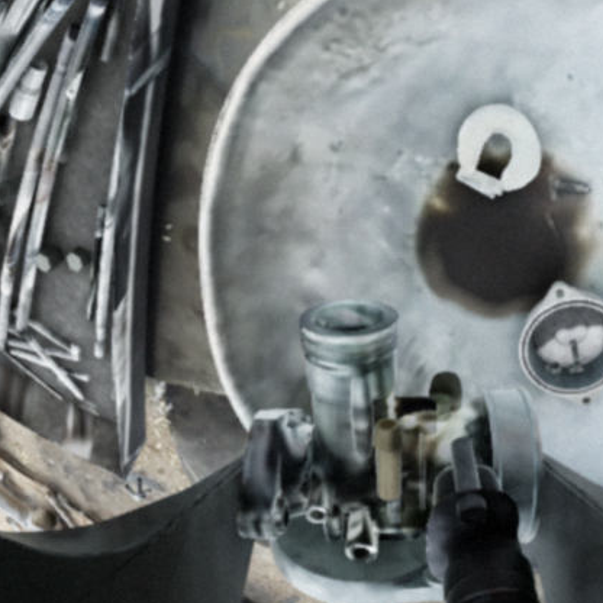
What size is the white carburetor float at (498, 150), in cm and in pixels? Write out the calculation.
Actual size ≈ 4.2 cm
Opposite edges: (497, 194), (501, 104)
Apparent size = √((501 − 497)² + (194 − 104)²) = 90 px
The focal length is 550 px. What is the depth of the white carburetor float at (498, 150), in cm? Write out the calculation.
Distance from the camera = focal length × actual size ÷ apparent size = 550 × 4.2 ÷ 90 = 25.7 cm
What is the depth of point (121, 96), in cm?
27.6
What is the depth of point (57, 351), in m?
0.35
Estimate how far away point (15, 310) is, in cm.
34.3
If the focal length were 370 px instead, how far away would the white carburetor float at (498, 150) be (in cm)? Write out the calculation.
Distance from the camera = focal length × actual size ÷ apparent size = 370 × 4.2 ÷ 90 = 17.3 cm
